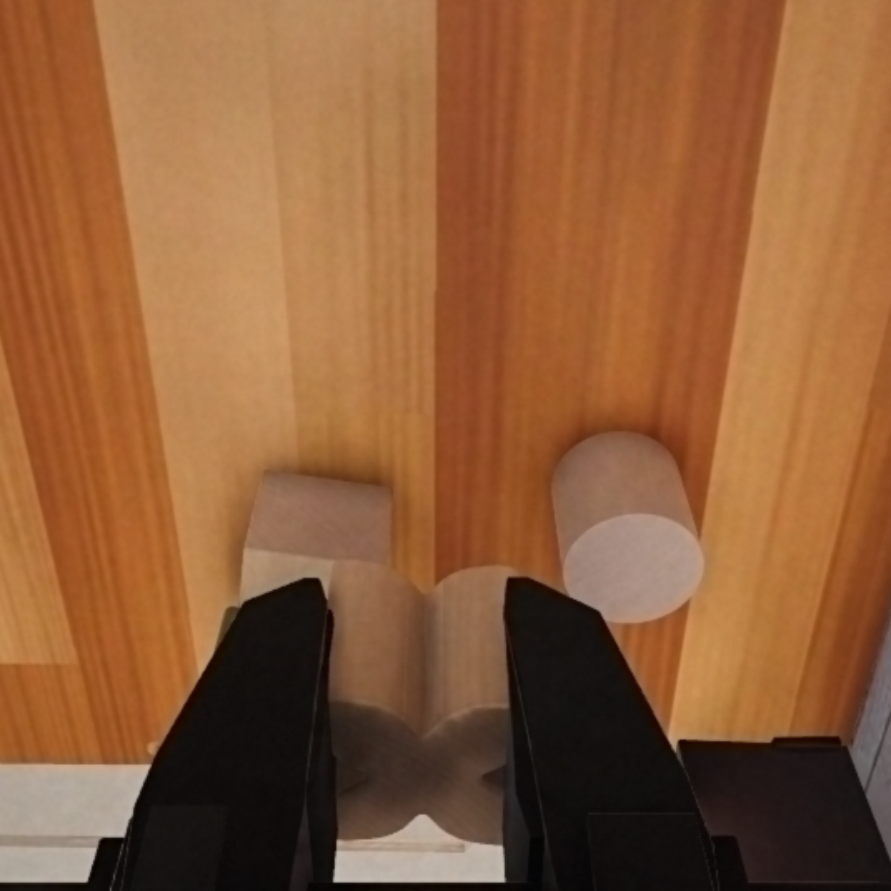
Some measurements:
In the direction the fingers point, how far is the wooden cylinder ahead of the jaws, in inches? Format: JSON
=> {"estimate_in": 2.9}
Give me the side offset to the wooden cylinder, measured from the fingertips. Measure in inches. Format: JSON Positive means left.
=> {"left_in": -1.6}
